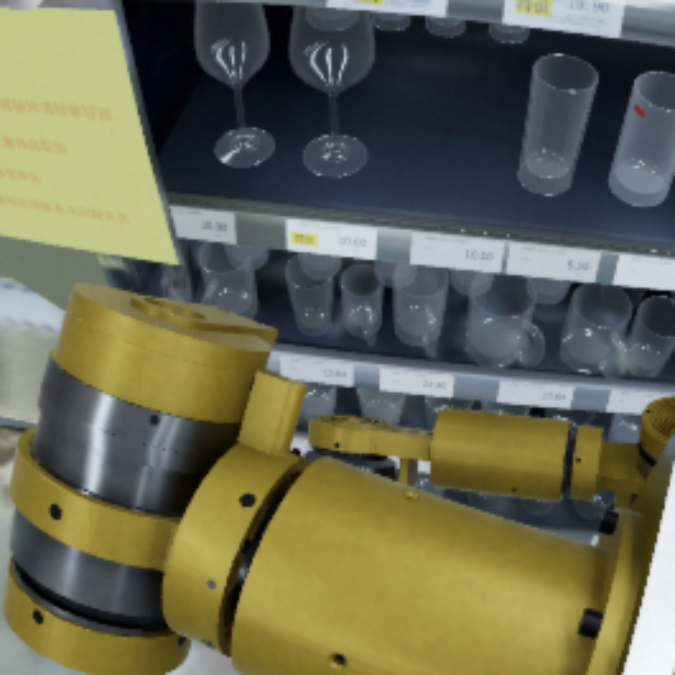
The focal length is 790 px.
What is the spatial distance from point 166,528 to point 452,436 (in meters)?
0.334

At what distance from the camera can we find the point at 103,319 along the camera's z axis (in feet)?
0.993

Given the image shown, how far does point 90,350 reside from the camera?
0.304 meters

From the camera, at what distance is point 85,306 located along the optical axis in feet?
1.013

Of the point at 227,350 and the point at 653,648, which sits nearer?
the point at 653,648

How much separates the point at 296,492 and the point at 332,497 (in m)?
0.014

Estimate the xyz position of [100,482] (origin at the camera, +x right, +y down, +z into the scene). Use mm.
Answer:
(-95, 59, 305)

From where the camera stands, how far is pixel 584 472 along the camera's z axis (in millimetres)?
566

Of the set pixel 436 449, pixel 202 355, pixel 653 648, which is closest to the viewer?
pixel 653 648

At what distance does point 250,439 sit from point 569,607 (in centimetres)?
14.3

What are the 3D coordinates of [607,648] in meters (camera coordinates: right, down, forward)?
(0.083, 0.103, 0.231)

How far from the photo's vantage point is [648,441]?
1.775 ft

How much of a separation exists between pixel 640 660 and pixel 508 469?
1.214ft

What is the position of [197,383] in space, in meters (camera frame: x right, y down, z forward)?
(-0.055, 0.019, 0.307)

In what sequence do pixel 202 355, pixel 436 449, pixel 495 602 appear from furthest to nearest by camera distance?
1. pixel 436 449
2. pixel 202 355
3. pixel 495 602

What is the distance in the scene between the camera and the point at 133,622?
0.323 m

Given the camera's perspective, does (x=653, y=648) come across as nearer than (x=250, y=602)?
Yes

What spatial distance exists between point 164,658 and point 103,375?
0.132m

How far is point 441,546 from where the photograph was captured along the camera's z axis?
0.915 feet

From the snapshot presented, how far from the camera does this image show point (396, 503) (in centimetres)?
29.7

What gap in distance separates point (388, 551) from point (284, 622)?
4.6 centimetres

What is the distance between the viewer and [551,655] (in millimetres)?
250
